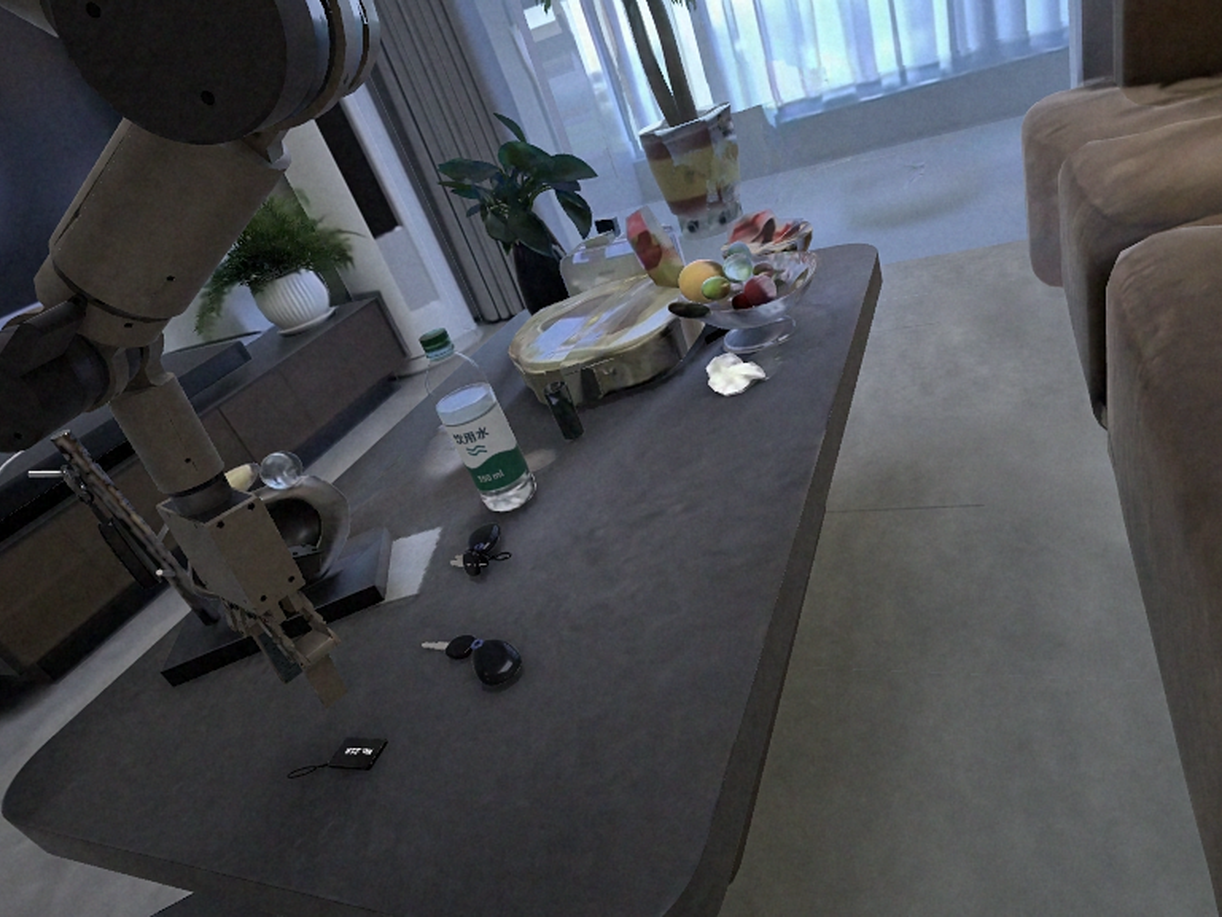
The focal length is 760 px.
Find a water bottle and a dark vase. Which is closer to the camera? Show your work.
Water bottle: at (457, 378), depth ≈ 82.5 cm
Dark vase: at (537, 250), depth ≈ 137.1 cm
Comparison: 82.5 < 137.1
Answer: water bottle
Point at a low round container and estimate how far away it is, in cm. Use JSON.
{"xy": [670, 352], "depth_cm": 109.5}
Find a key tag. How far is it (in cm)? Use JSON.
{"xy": [346, 755], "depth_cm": 64.2}
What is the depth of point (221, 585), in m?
0.57
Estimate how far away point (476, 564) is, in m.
0.80
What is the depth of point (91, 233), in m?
0.39
